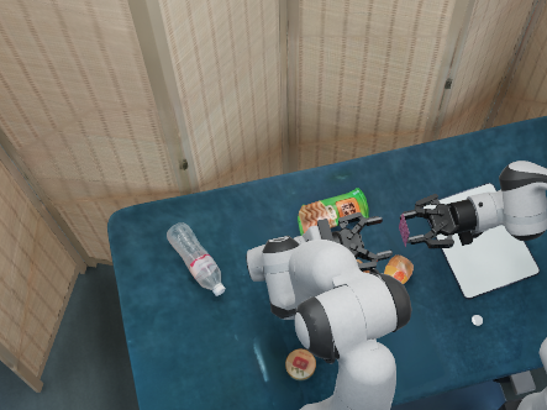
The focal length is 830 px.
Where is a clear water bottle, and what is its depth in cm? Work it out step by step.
Position in the image: (196, 252)
Edges: (173, 226), (215, 285)
Apparent size = sqrt((215 - 173)**2 + (285 - 226)**2) = 72 px
Actual size ~ 19.8 cm
Distance = focal length * actual size / apparent size = 830 * 19.8 / 72 = 228.2 cm
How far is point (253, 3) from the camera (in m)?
2.113
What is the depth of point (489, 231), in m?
2.296
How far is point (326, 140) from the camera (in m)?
2.823
